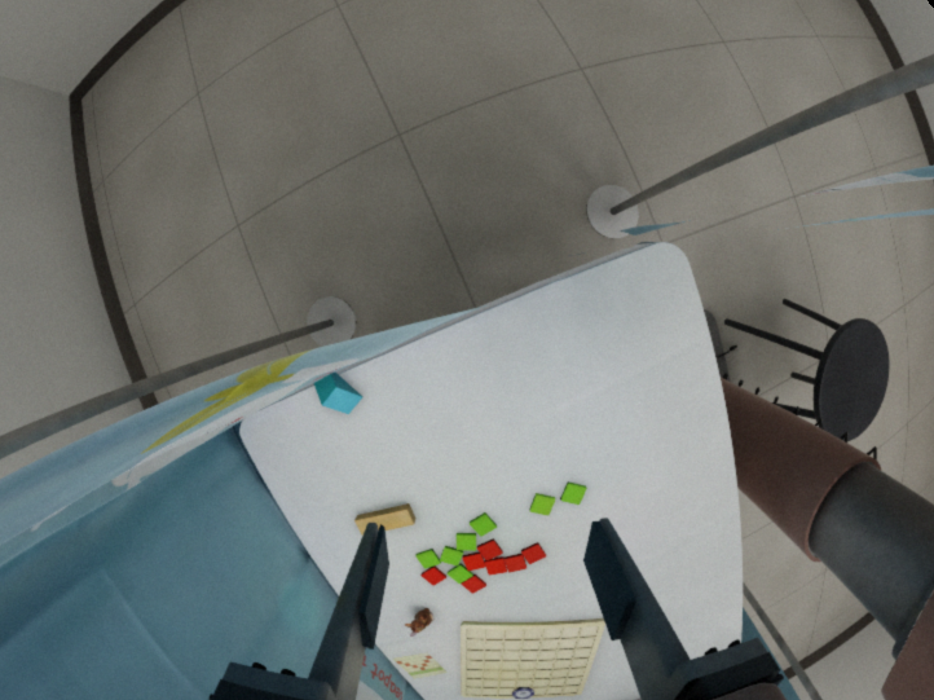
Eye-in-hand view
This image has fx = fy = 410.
> Approach-axis distance from fingertips to the point at (x=701, y=390), please. (Unit: inches)
~11.2 inches
> If we only count the gripper's forward direction, how far is the point at (x=589, y=350) from the fingertips, in inches?
~11.8 inches
> Looking at the image, how far left or right of the fingertips is the point at (x=701, y=390), in inches?
11.1 inches to the right
> Quick one: lateral offset from the jaws to the point at (x=589, y=350), in inches?
5.2 inches to the right
> Under 10 inches from my fingertips to the point at (x=296, y=476)? Reply YES or NO.
NO
